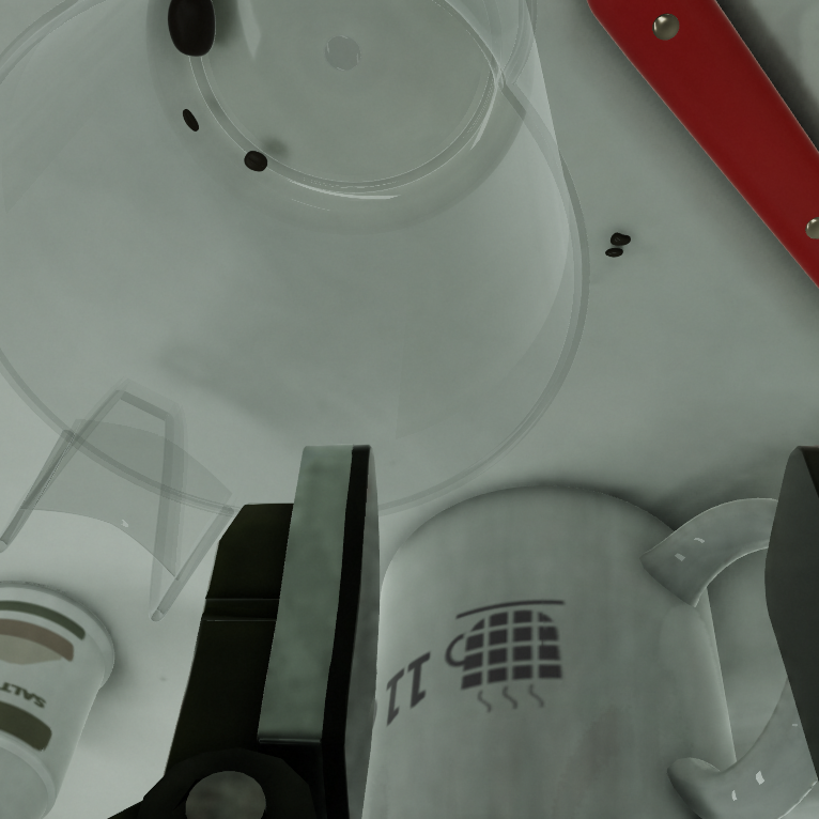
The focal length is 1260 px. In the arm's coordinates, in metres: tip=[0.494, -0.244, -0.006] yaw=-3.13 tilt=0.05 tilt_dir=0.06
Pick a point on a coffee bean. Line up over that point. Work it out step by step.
Coffee bean: pixel (197, 14)
Going straight down, the gripper lands at: (561, 218)
Gap right in the picture ≈ -0.064 m
Gap up in the picture ≈ 0.010 m
Picture right, in the arm's axes = (cos(yaw), sin(yaw)) = (cos(-3.13), sin(-3.13)) = (-1.000, -0.012)
Picture up, in the arm's axes = (-sin(yaw), cos(yaw)) = (0.012, -1.000)
Move = gap right · picture right + gap up · picture up = -0.064 · (-1.000, -0.012) + 0.010 · (0.012, -1.000) = (0.064, -0.009) m
Target = tip + move = (0.494, -0.244) + (0.064, -0.009) = (0.558, -0.253) m
Length of the move = √(0.064² + (-0.009)²) = 0.065 m
Lined up before moving (within 0.02 m)? 0.065 ≥ 0.02, so no
